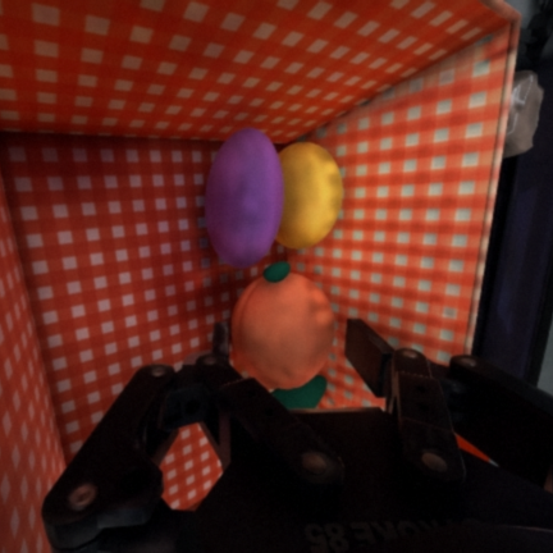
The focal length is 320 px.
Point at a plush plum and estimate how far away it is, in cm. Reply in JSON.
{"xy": [246, 161], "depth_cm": 12.2}
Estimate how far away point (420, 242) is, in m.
0.14
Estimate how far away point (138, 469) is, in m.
0.07
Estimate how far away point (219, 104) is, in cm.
12.5
